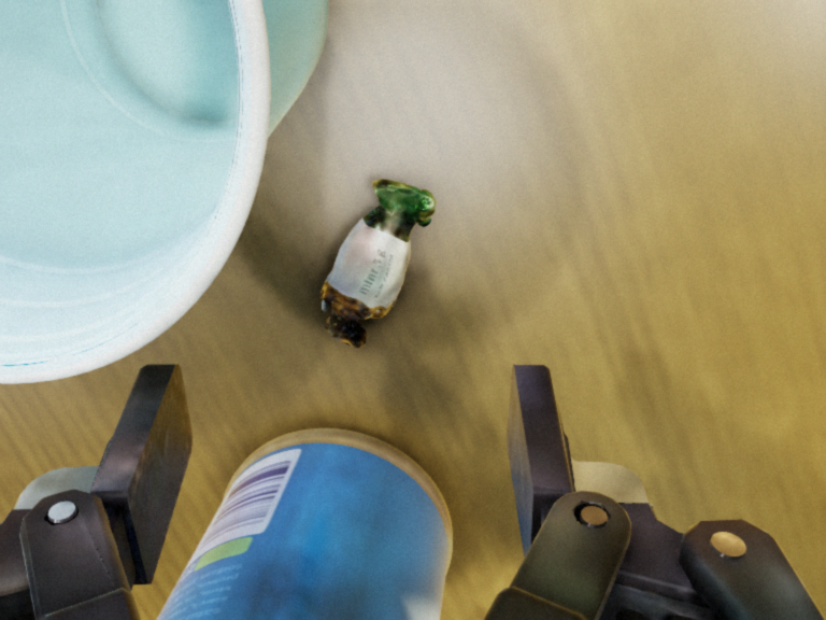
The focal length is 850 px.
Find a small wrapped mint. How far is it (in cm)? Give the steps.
Position in the image: (360, 264)
Edge pixels: (340, 246), (404, 274)
Apparent size = √((404 − 340)² + (274 − 246)²) = 70 px
Actual size ≈ 1.9 cm
Distance = focal length × actual size / apparent size = 850 × 1.9 / 70 = 23.1 cm
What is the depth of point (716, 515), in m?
0.26
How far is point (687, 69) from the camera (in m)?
0.21
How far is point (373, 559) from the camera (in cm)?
21.5
